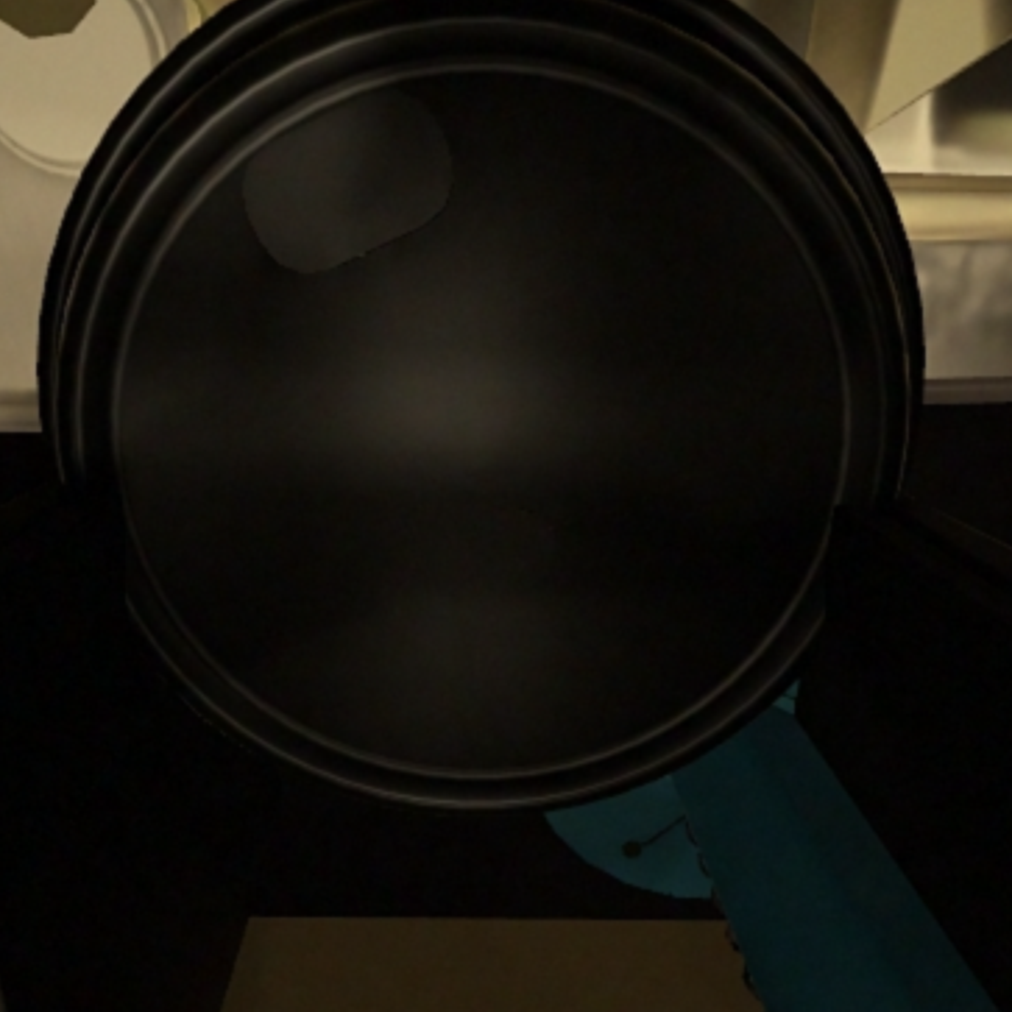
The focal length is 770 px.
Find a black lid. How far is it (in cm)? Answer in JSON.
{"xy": [625, 327], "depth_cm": 6.3}
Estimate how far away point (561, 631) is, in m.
0.071
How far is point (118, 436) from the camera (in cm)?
6.7
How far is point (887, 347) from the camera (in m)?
0.062
